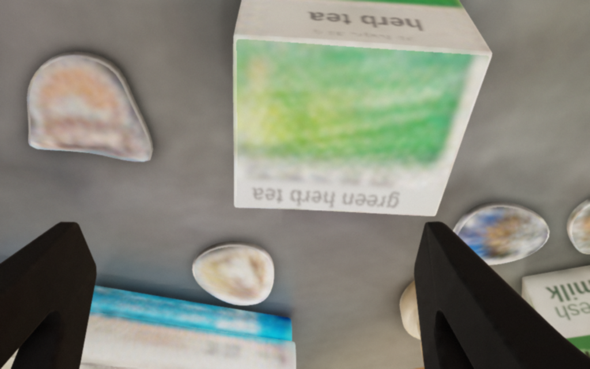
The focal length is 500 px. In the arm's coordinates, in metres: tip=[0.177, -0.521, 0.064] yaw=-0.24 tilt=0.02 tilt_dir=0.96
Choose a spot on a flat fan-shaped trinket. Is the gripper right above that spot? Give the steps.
Flat fan-shaped trinket: at (80, 104)
Spot straight below the gripper: (269, 38)
Error right in the picture ≈ -0.100 m
Error up in the picture ≈ -0.067 m
Picture right, in the arm's axes = (cos(yaw), sin(yaw)) = (cos(-0.24), sin(-0.24)) = (0.971, -0.238)
Picture up, in the arm's axes = (-sin(yaw), cos(yaw)) = (0.238, 0.971)
Move = error right × picture right + error up × picture up = -0.100 × (0.971, -0.238) + (-0.067) × (0.238, 0.971) = (-0.113, -0.041) m
New position = tip + move = (0.177, -0.521) + (-0.113, -0.041) = (0.064, -0.562) m
Length of the move = √((-0.113)² + (-0.041)²) = 0.120 m
Lined up (within 0.02 m)? 0.120 ≥ 0.02, so no
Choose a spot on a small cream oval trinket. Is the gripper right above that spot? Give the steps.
Small cream oval trinket: at (239, 269)
Spot straight below the gripper: (269, 38)
Error right in the picture ≈ -0.029 m
Error up in the picture ≈ -0.198 m
Picture right, in the arm's axes = (cos(yaw), sin(yaw)) = (cos(-0.24), sin(-0.24)) = (0.971, -0.238)
Picture up, in the arm's axes = (-sin(yaw), cos(yaw)) = (0.238, 0.971)
Move = error right × picture right + error up × picture up = -0.029 × (0.971, -0.238) + (-0.198) × (0.238, 0.971) = (-0.075, -0.185) m
New position = tip + move = (0.177, -0.521) + (-0.075, -0.185) = (0.102, -0.706) m
Length of the move = √((-0.075)² + (-0.185)²) = 0.200 m
Lined up (within 0.02 m)? 0.200 ≥ 0.02, so no
